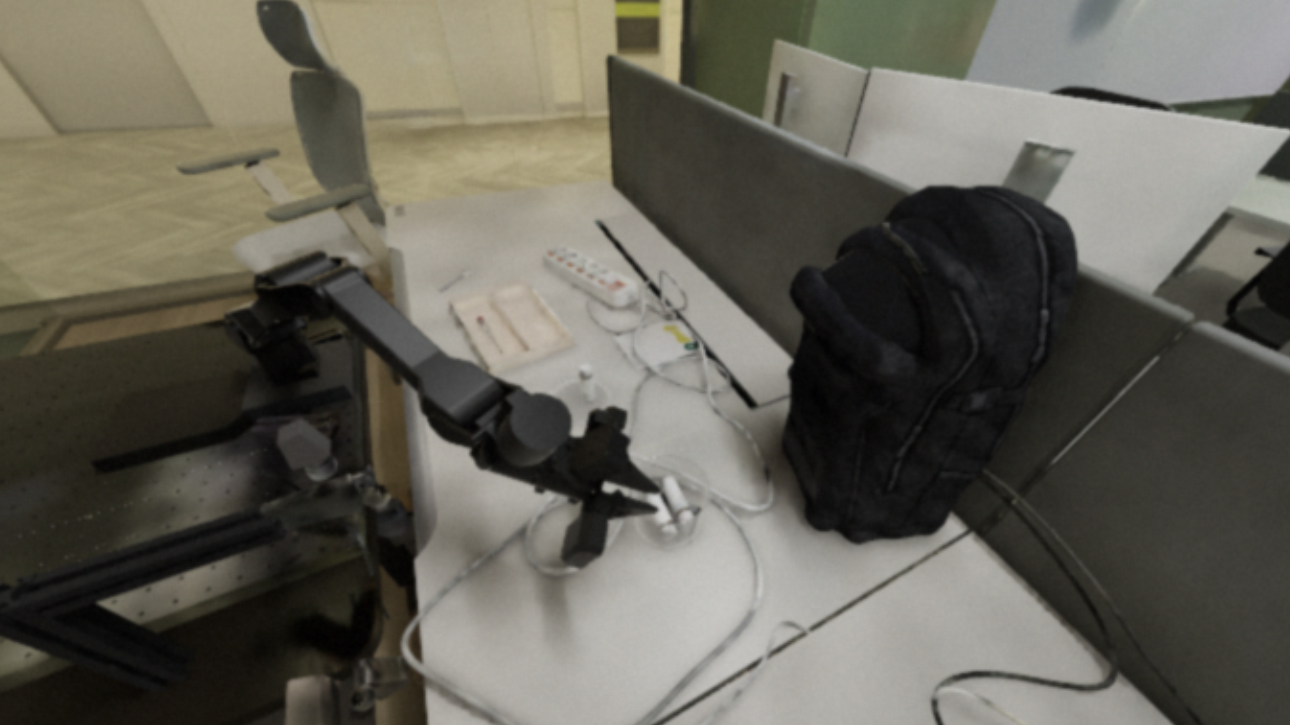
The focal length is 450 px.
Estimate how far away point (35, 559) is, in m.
0.557
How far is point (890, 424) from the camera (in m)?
0.547
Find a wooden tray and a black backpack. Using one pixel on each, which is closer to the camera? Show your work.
Wooden tray: pixel (535, 327), depth ≈ 101.3 cm
Black backpack: pixel (896, 292), depth ≈ 49.1 cm
Depths: 49.1 < 101.3
Closer: black backpack
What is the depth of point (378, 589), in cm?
59.0
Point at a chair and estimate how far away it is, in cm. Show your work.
Pixel: (357, 217)
Edge pixels: (180, 171), (366, 130)
Size in pixels = √((366 - 180)² + (171 - 130)²) = 190 px
Real size ≈ 72.2 cm
Distance from the camera = focal length × real size / size in pixels = 450 × 72.2 / 190 = 171.0 cm
